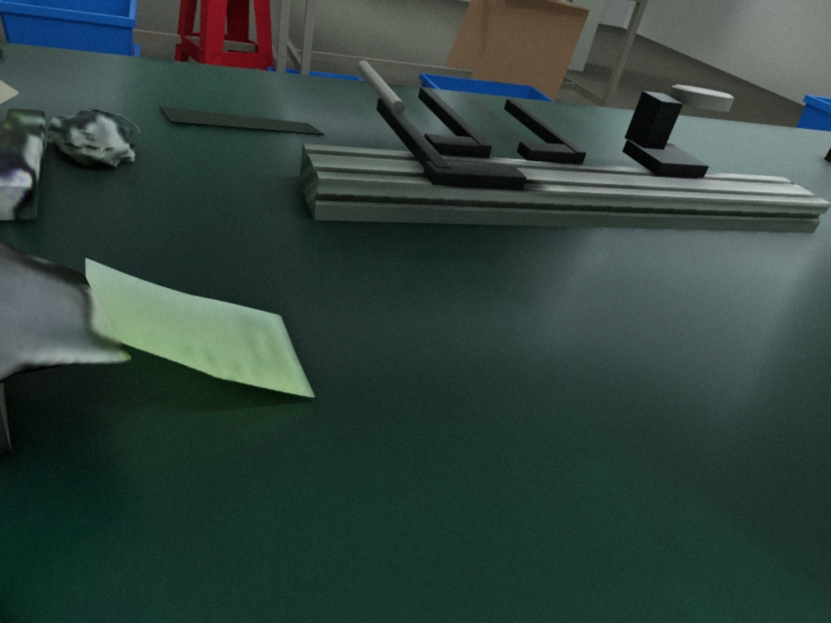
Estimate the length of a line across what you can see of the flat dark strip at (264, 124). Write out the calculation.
Actual span: about 13.1 cm
Opposite edges: (164, 114), (320, 131)
Span in the image = sqrt((320 - 164)^2 + (131 - 114)^2) = 157 px
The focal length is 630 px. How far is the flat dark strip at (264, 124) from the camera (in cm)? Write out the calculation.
Distance from the camera = focal length * actual span / span in the image = 630 * 13.1 / 157 = 52.6 cm
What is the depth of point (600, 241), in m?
0.497
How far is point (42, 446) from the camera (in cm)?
24.0
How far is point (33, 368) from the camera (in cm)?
19.9
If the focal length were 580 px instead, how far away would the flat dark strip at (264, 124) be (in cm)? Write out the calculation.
Distance from the camera = focal length * actual span / span in the image = 580 * 13.1 / 157 = 48.4 cm
